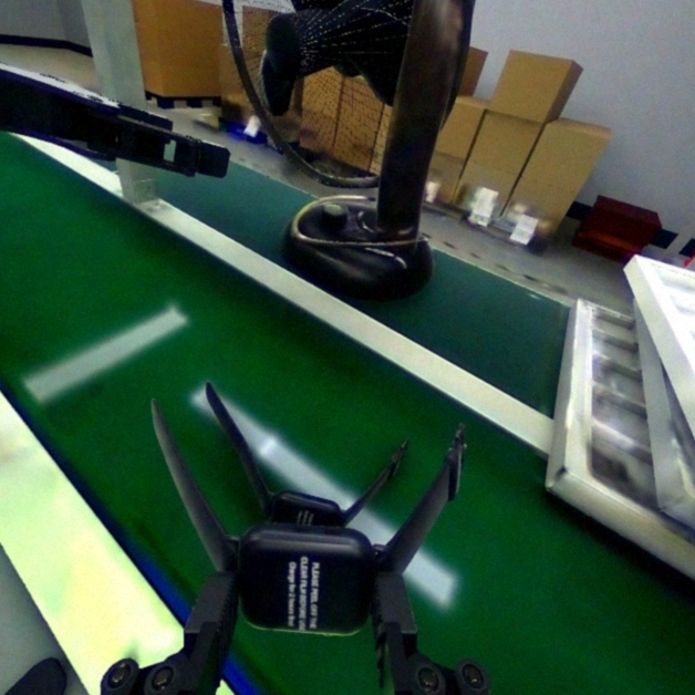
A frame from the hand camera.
What's the approach distance from the fingertips to the black desk fan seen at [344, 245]?
[A] 51.3 centimeters
[B] 34.7 centimeters
[C] 23.5 centimeters
-> [B] 34.7 centimeters
Quick one: lateral offset from the jaws to the black desk fan?
[A] 2.7 centimeters to the right
[B] 2.7 centimeters to the left
-> [A] 2.7 centimeters to the right
Measure how far the black desk fan sits above or below the gripper's centerline in the wrist view.
[A] 12.0 centimeters up
[B] 12.0 centimeters down
-> [A] 12.0 centimeters up
